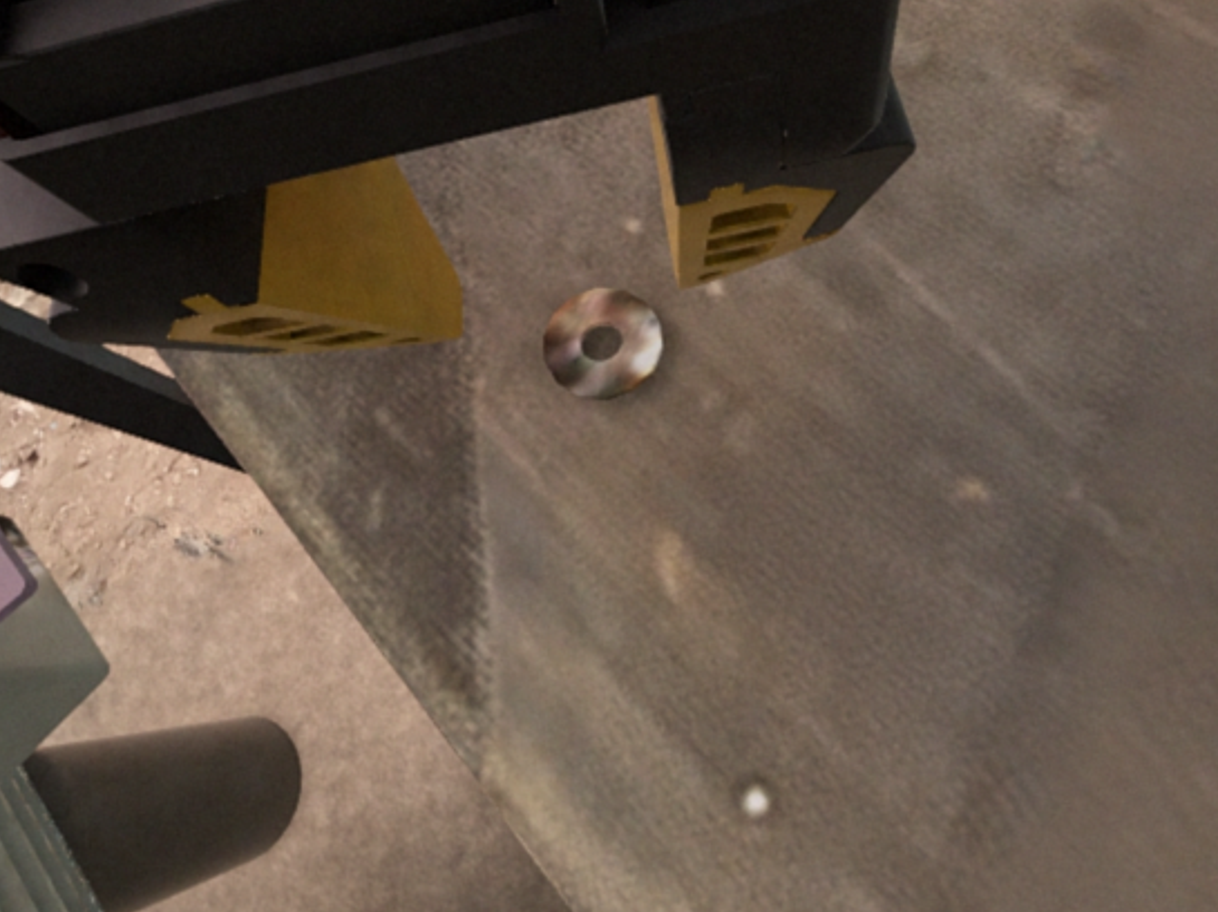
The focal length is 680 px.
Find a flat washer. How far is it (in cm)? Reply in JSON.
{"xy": [582, 316], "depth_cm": 17.3}
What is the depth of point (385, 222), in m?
0.117
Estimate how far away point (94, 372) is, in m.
0.483
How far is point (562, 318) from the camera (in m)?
0.173
